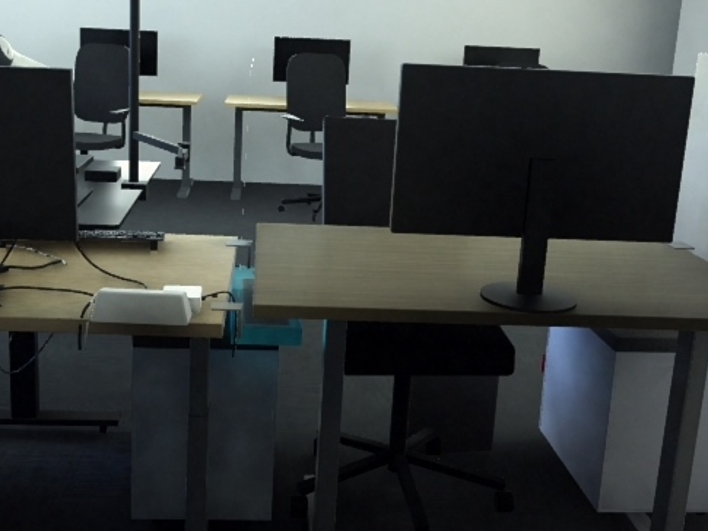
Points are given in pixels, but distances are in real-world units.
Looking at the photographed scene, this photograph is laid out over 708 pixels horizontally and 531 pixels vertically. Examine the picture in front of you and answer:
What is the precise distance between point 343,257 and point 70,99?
2.493 ft

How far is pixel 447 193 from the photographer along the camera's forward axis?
6.088 ft

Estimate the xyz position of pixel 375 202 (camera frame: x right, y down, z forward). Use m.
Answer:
(0.064, -0.188, 2.649)

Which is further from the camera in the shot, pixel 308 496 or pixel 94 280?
pixel 308 496

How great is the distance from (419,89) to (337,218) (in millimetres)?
878

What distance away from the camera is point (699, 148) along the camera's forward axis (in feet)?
8.078

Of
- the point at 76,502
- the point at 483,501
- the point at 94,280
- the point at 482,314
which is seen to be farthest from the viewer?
the point at 483,501

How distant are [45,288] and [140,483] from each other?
2.294 feet

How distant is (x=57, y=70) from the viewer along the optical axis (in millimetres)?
1708

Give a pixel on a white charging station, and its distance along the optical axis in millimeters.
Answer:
(167,309), 1751 millimeters

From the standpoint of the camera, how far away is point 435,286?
198.2 centimetres

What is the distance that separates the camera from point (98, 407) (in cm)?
308.1

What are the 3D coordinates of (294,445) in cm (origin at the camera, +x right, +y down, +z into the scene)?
(-19.5, 58.0, 291.8)

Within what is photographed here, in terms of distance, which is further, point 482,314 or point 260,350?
point 260,350

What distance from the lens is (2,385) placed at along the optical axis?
319.7 cm

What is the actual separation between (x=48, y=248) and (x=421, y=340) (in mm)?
979

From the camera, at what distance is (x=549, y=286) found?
78.82 inches

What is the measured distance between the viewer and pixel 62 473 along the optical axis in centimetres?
263.8
